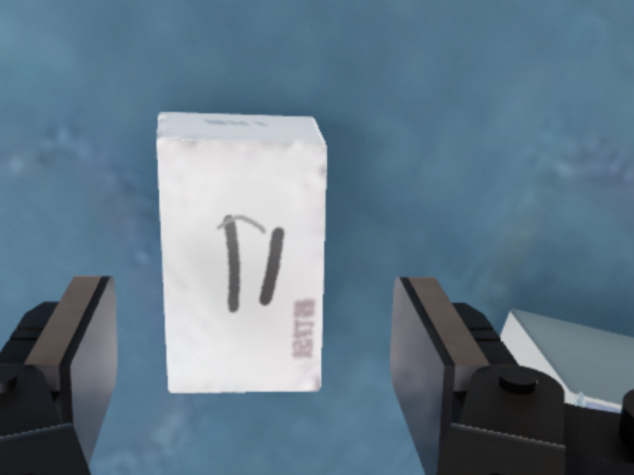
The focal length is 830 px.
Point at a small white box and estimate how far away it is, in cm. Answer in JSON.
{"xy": [215, 231], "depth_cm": 18.1}
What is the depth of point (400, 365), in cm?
14.9
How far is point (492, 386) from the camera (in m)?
0.111
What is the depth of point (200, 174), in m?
0.177
